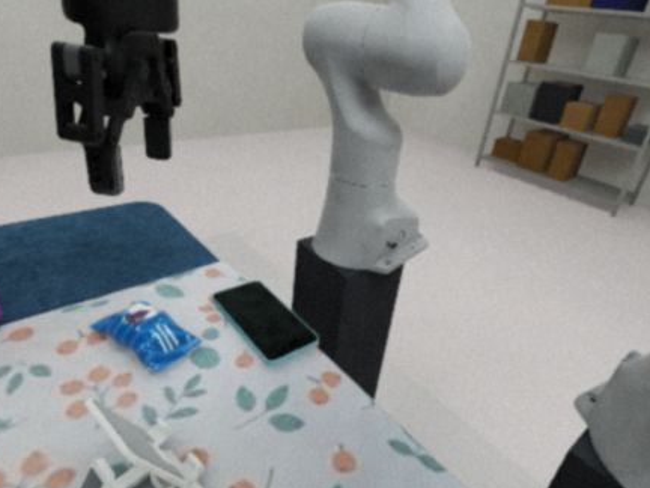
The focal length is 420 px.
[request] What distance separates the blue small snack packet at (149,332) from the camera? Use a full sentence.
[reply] The distance from the camera to the blue small snack packet at (149,332) is 48.7 centimeters.
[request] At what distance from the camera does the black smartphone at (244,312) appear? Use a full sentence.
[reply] The camera is separated from the black smartphone at (244,312) by 55.9 centimeters.
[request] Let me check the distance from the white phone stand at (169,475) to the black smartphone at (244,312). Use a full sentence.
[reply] The real-world distance between the white phone stand at (169,475) and the black smartphone at (244,312) is approximately 25.4 centimeters.
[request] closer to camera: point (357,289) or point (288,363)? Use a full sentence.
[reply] Between point (357,289) and point (288,363), the lens is nearest to point (288,363).
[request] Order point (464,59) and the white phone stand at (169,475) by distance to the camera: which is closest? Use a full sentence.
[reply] Between point (464,59) and the white phone stand at (169,475), the one that comes first in depth is the white phone stand at (169,475).
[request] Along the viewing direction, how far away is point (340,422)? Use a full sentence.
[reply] The camera is separated from point (340,422) by 44.0 centimeters.
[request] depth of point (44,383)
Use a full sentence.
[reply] Looking through the camera, point (44,383) is about 44.9 centimeters away.
